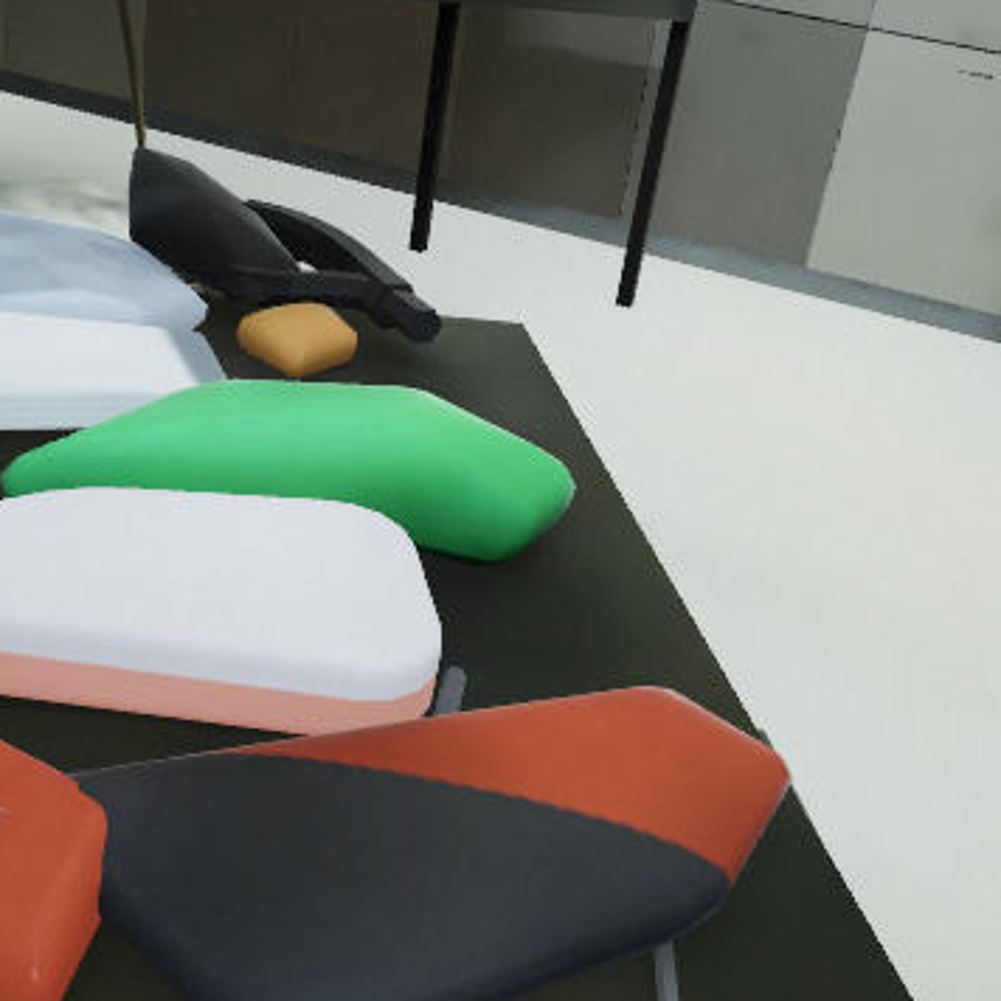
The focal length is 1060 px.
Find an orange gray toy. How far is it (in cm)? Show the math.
Location: (569, 842)
Edges: (115, 929), (767, 825)
Size in the image = sqrt((767 - 115)^2 + (929 - 825)^2) = 660 px
Real size: about 6.6 cm
Depth = focal length * real size / size in the image = 1060 * 6.6 / 660 = 10.6 cm
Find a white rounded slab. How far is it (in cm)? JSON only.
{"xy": [319, 575], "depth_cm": 14.0}
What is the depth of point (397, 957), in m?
0.092
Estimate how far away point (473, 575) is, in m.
0.170
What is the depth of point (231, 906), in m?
0.094
